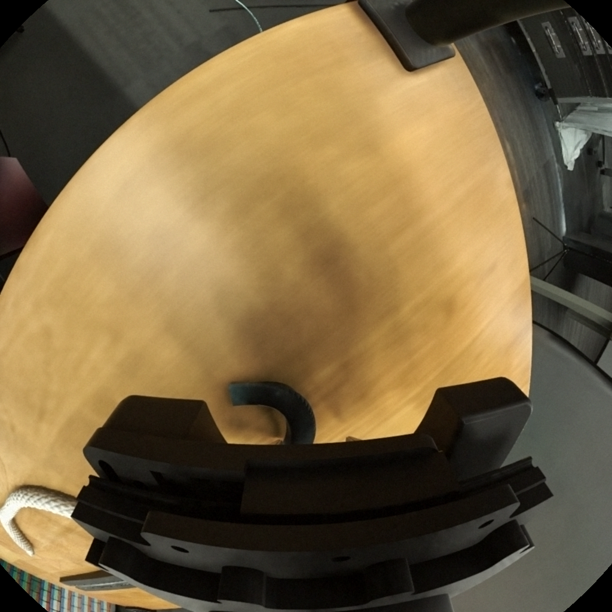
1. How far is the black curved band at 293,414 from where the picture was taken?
134 mm
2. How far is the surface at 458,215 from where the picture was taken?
133 mm
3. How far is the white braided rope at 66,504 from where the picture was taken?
119 mm
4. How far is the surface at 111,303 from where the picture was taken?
98 mm
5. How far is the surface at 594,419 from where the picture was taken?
363 mm
